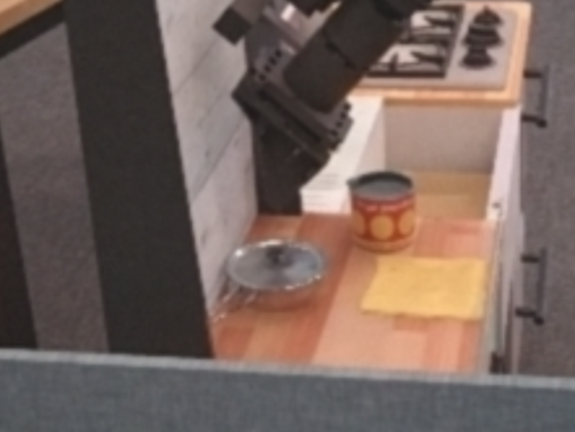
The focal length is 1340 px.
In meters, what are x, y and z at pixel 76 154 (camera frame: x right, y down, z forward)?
(-0.453, -0.131, 2.857)

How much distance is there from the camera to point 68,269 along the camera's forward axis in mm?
2398

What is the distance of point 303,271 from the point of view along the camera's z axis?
3.951 ft

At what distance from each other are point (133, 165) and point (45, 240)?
5.078 feet

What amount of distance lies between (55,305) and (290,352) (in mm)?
1213

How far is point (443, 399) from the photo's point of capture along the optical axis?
87.1 centimetres

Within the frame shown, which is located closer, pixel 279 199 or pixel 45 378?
pixel 45 378

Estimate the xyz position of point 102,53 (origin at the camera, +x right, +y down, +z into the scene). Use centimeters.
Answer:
(-13.4, -11.8, 95.9)

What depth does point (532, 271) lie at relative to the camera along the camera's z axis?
2.29m

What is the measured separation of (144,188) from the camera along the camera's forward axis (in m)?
1.00

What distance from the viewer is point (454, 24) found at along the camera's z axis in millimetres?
1793

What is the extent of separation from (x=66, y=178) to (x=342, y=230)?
151.2 centimetres

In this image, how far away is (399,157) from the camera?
1.68m

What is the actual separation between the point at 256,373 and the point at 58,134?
7.077 feet

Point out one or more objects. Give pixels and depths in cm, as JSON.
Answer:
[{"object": "yellow cloth", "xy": [412, 284], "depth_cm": 122.0}, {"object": "silver container", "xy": [274, 305], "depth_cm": 118.8}]

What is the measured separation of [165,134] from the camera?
0.98 metres
